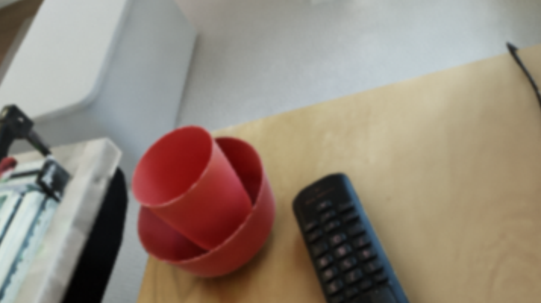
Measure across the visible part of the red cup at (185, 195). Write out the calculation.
True size ≈ 6.8 cm
Edge pixels: (162, 219), (225, 156)
Size in the image = √((225 - 162)² + (219 - 156)²) = 89 px
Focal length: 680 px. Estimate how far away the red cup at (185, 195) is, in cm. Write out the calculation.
Depth = focal length × true size / size in the image = 680 × 6.8 / 89 = 52.0 cm
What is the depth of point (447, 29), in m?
1.704
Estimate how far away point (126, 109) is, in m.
1.819
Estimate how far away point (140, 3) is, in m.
2.029
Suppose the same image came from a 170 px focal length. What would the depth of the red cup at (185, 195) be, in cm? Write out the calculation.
Depth = focal length × true size / size in the image = 170 × 6.8 / 89 = 13.0 cm
